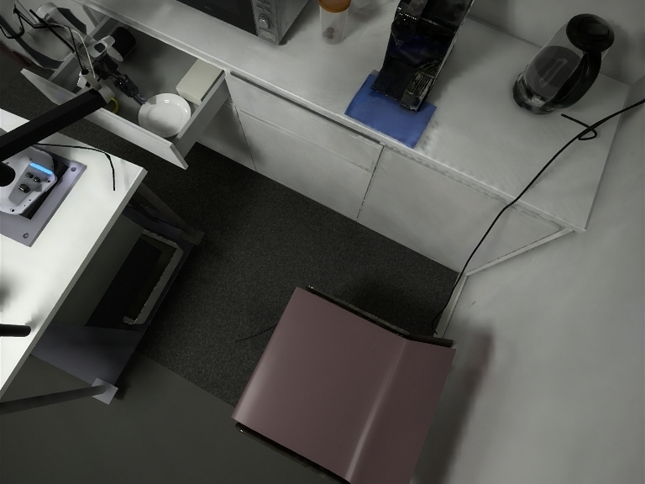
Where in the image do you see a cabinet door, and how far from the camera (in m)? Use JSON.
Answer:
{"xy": [412, 207], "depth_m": 1.388}

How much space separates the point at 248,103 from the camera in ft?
4.19

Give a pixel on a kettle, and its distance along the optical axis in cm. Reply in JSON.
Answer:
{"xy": [553, 74], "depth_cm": 97.5}

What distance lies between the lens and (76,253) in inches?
42.47

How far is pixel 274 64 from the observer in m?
1.13

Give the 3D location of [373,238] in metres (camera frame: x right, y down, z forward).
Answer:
(0.281, -0.021, 1.919)

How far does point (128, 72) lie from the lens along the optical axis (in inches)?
52.57

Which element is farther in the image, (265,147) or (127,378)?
(127,378)

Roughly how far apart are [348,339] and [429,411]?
1.240 ft

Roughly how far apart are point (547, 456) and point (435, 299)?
1113 mm

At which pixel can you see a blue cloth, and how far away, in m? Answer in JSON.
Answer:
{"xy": [408, 132], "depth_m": 1.067}

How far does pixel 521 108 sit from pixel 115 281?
5.170 feet

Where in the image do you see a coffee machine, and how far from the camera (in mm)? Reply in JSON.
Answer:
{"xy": [405, 75], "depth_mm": 1125}

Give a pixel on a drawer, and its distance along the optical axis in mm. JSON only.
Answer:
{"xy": [285, 119], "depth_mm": 1247}

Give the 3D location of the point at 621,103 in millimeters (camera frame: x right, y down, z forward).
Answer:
(973, -449, 1129)

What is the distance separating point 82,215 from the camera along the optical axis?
3.658ft

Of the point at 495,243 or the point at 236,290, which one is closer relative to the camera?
the point at 495,243

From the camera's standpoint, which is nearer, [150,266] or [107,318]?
[107,318]

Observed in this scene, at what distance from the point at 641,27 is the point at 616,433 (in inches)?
43.67

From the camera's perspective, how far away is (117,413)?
1638mm

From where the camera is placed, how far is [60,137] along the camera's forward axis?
119.6cm

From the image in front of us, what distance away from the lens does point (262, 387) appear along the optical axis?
1.17 meters
